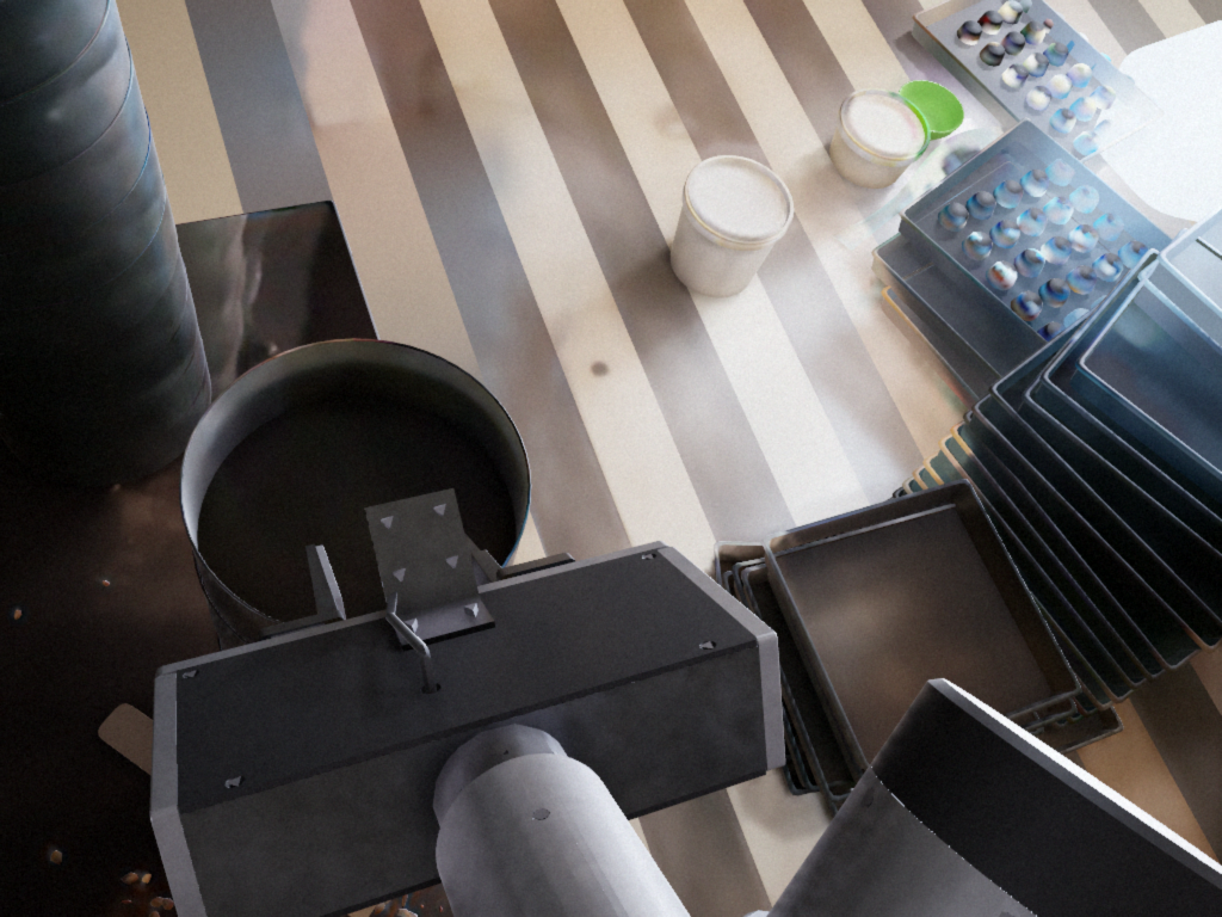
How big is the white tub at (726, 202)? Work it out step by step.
Physical size: about 24.2 cm
Opposite edges: (681, 281), (763, 166)
Apparent size = sqrt((763 - 681)^2 + (281 - 166)^2) = 141 px
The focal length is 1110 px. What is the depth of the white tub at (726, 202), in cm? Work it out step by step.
Depth = focal length * physical size / apparent size = 1110 * 24.2 / 141 = 190.5 cm
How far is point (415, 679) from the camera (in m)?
0.295
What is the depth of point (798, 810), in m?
1.584
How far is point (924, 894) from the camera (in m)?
0.141
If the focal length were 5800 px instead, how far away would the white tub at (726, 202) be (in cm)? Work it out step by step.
Depth = focal length * physical size / apparent size = 5800 * 24.2 / 141 = 995.5 cm
